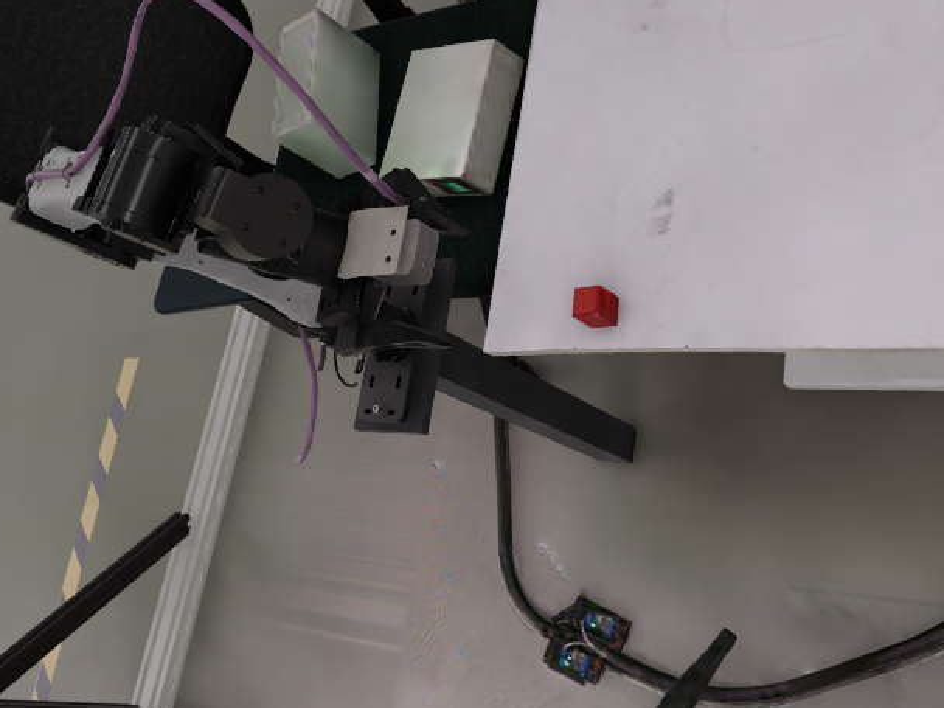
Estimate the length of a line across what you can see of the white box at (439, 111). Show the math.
Physical size: about 16.0 cm
Endpoints: (399, 101), (507, 128)
Size in pixels = sqrt((507 - 399)^2 + (128 - 101)^2) = 111 px
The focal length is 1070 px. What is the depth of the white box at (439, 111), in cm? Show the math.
Depth = focal length * physical size / size in pixels = 1070 * 16.0 / 111 = 154.2 cm
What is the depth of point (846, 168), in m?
1.031
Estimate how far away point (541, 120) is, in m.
1.281
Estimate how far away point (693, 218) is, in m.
1.105
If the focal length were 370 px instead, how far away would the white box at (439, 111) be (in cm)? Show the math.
Depth = focal length * physical size / size in pixels = 370 * 16.0 / 111 = 53.3 cm
